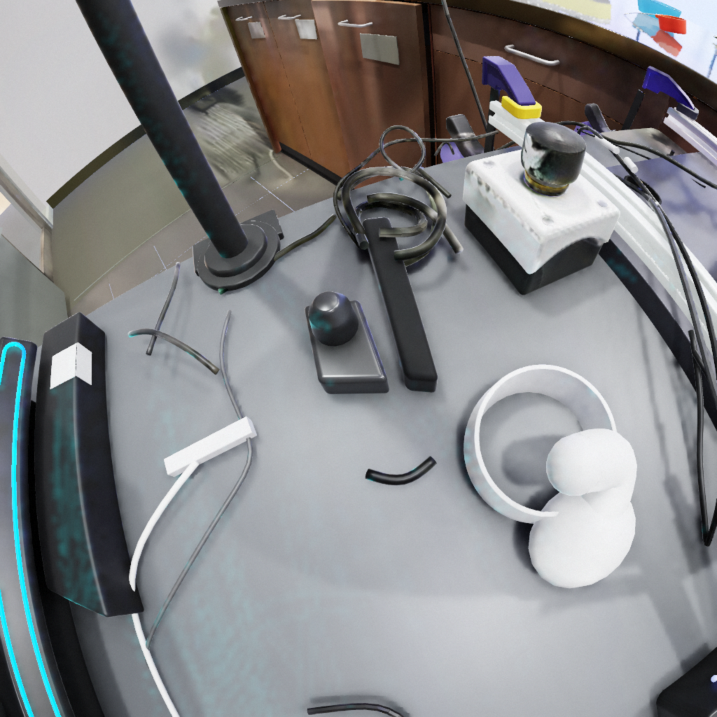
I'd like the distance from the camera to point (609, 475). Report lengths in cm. 12.2
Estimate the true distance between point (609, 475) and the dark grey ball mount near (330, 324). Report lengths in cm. 15.0
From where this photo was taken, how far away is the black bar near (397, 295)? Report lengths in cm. 21.5
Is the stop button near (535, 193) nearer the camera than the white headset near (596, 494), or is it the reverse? white headset
